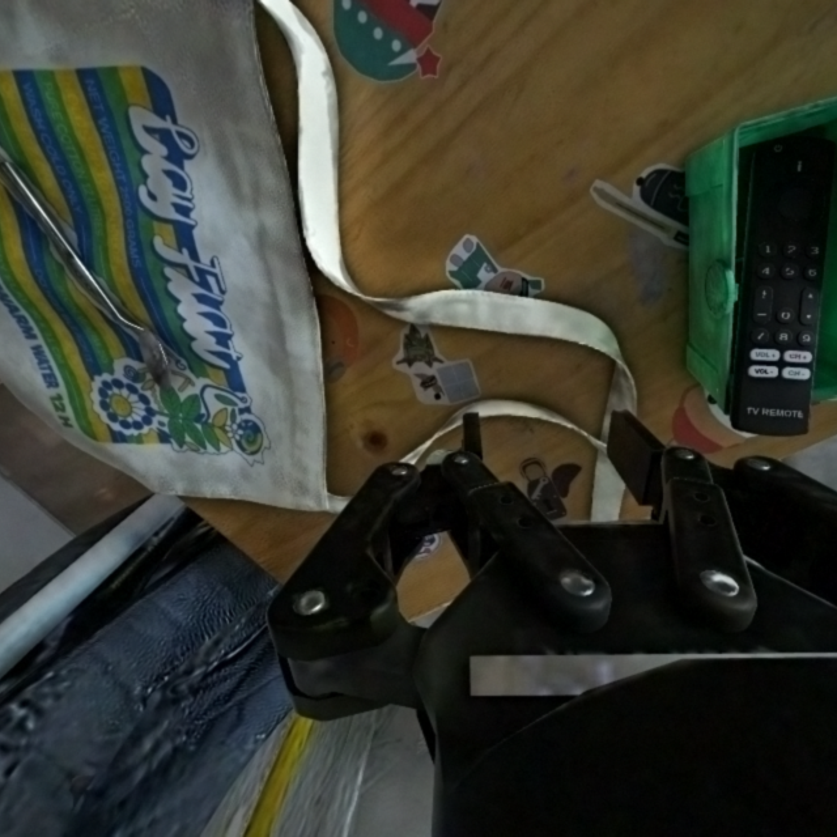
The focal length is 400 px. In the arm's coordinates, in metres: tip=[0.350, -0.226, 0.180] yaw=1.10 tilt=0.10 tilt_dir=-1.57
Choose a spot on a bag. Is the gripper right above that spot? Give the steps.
Bag: at (169, 111)
Going straight down, the gripper lands at: (527, 345)
Error right in the picture: about -0.215 m
Error up in the picture: about 0.142 m
Picture right, in the arm's axes = (cos(yaw), sin(yaw)) = (cos(1.10), sin(1.10)) = (0.454, 0.891)
Picture up, in the arm's axes = (-sin(yaw), cos(yaw)) = (-0.891, 0.454)
Move = error right * picture right + error up * picture up = -0.215 * (0.454, 0.891) + 0.142 * (-0.891, 0.454) = (-0.224, -0.127) m
Goal = tip + move = (0.350, -0.226) + (-0.224, -0.127) = (0.126, -0.353) m
Length of the move = sqrt((-0.224)^2 + (-0.127)^2) = 0.257 m
Lined up (within 0.02 m)? 0.257 >= 0.02, so no
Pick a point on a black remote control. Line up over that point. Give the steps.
Black remote control: at (778, 319)
Going straight down, the gripper lands at: (527, 345)
Error right in the picture: about 0.124 m
Error up in the picture: about 0.030 m
Picture right, in the arm's axes = (cos(yaw), sin(yaw)) = (cos(1.10), sin(1.10)) = (0.454, 0.891)
Picture up, in the arm's axes = (-sin(yaw), cos(yaw)) = (-0.891, 0.454)
Move = error right * picture right + error up * picture up = 0.124 * (0.454, 0.891) + 0.030 * (-0.891, 0.454) = (0.030, 0.124) m
Goal = tip + move = (0.350, -0.226) + (0.030, 0.124) = (0.380, -0.102) m
Length of the move = sqrt(0.030^2 + 0.124^2) = 0.128 m
Already lined up (within 0.02 m)? 0.128 >= 0.02, so no
